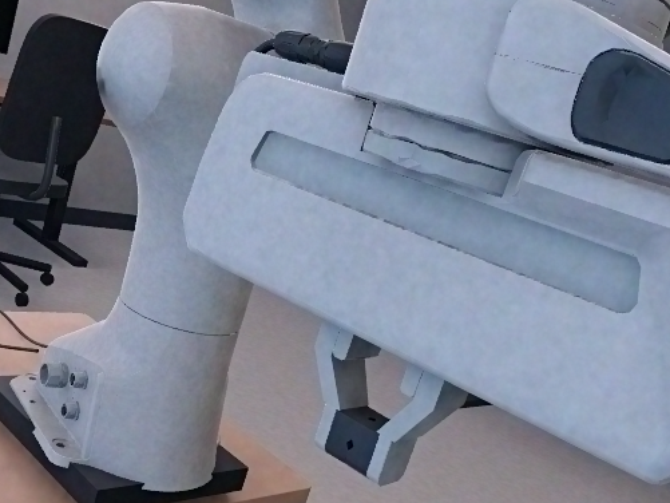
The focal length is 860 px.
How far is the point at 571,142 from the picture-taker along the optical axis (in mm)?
228

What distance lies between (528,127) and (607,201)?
0.028 meters

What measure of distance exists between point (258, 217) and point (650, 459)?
0.496ft

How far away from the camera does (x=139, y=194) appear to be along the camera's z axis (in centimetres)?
69.4

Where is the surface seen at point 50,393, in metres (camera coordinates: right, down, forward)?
(-0.265, 0.133, 0.772)

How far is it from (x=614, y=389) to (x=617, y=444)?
1.5 cm

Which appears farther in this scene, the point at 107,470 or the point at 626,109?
the point at 107,470

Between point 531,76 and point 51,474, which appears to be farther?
point 51,474

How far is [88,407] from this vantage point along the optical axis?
0.709m

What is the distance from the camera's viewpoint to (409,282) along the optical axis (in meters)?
0.272

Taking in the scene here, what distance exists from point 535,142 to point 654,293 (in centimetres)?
5.0

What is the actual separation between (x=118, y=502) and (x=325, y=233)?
0.481m

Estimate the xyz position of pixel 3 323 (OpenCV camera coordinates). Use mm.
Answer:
(-417, 90, 1041)

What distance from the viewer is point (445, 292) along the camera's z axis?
0.867 feet

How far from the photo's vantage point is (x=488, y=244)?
26.0 cm

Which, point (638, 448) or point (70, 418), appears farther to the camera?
point (70, 418)

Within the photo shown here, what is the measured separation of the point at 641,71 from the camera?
0.220m

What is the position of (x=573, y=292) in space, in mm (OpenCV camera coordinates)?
(65, 12, 245)

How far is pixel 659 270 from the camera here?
22.8 cm

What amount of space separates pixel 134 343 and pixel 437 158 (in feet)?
1.625

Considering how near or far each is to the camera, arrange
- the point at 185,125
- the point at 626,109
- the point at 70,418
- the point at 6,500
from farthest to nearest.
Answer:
the point at 70,418 → the point at 6,500 → the point at 185,125 → the point at 626,109

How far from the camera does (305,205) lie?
297mm

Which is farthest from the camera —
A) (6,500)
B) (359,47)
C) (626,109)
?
(6,500)
